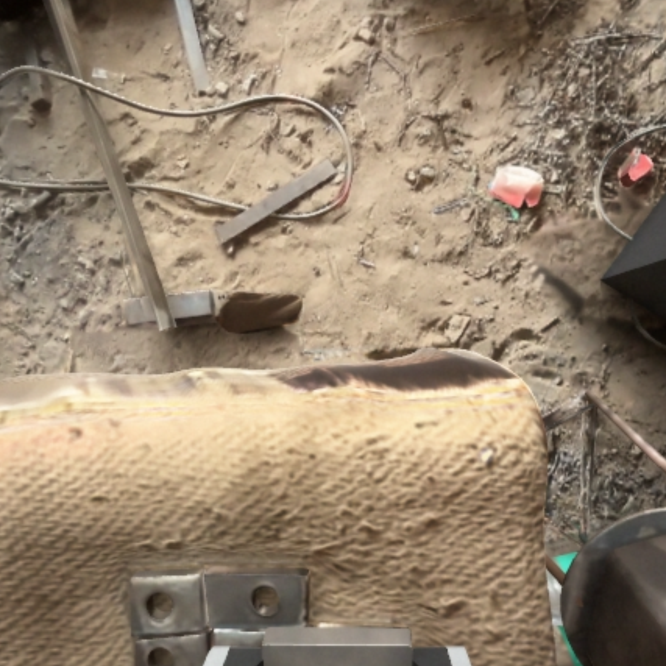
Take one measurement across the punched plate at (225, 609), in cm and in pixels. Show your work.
Real span ≈ 4.4 cm
Edges: (206, 597), (309, 597)
Span in pixels = 309 − 206 = 103 px
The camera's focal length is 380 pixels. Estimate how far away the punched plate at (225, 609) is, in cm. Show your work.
Distance from the camera = focal length × real span / span in pixels = 380 × 4.4 / 103 = 16.2 cm
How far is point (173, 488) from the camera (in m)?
0.158
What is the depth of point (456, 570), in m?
0.155
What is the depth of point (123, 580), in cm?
16.8
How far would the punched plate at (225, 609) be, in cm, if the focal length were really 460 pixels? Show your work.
Distance from the camera = focal length × real span / span in pixels = 460 × 4.4 / 103 = 19.7 cm
